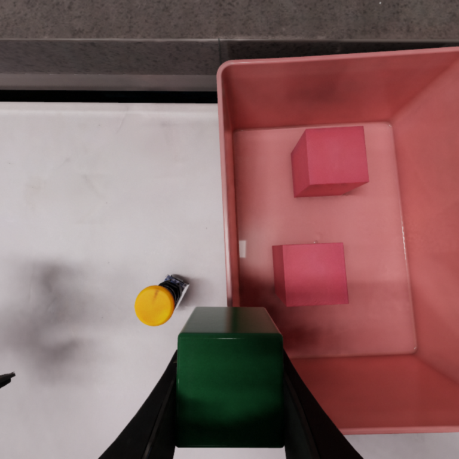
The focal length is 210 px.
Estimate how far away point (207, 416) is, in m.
0.094
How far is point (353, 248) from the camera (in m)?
0.269
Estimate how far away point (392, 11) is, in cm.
19.9
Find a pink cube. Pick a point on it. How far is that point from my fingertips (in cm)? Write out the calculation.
Where the fingertips would meet: at (229, 357), depth ≈ 12.1 cm
Pink cube: at (320, 169), depth ≈ 21.8 cm
Ahead = object depth - fingertip depth = 21.8 - 12.1 = 9.7 cm
Right of the fingertips ≈ 9.2 cm
Down from the fingertips ≈ -13.4 cm
Total distance = √(ahead² + right² + down²) = √(9.7² + 9.2² + (-13.4)²) = 18.9 cm
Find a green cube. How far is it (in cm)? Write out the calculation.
Position in the image: (230, 342)
Edges: (176, 376), (283, 377)
Apparent size = √((283 - 176)² + (377 - 376)²) = 107 px
Real size ≈ 4.8 cm
Depth = focal length × real size / apparent size = 210 × 4.8 / 107 = 9.4 cm
